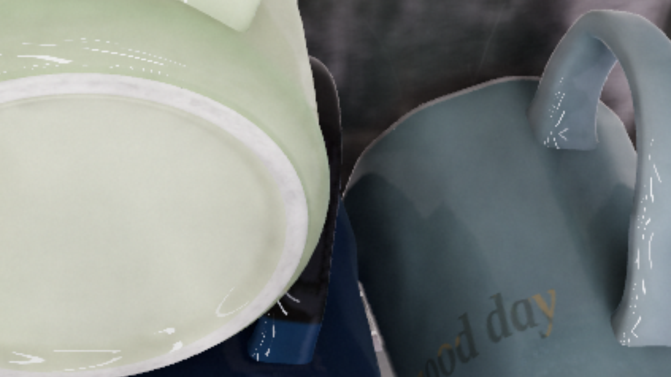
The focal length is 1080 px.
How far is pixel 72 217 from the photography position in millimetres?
163

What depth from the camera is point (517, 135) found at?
264 mm

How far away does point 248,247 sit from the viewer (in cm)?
17.5

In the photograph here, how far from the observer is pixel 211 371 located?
21.2 centimetres

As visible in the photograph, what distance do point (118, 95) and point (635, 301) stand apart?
0.129 m

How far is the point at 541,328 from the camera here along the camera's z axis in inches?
9.15

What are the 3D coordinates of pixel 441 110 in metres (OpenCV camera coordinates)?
(0.027, -0.020, 0.275)

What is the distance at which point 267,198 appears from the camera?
0.166 metres

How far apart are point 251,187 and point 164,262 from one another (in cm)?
2.1

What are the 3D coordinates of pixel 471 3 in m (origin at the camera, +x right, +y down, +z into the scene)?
(0.033, -0.044, 0.261)

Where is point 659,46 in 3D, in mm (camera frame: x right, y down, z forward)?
(70, -31, 235)

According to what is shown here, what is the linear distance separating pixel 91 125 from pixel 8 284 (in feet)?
0.118

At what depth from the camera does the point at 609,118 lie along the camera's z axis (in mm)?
287

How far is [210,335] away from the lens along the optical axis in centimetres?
18.6

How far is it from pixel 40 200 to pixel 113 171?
0.012m

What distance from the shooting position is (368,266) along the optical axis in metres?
0.279
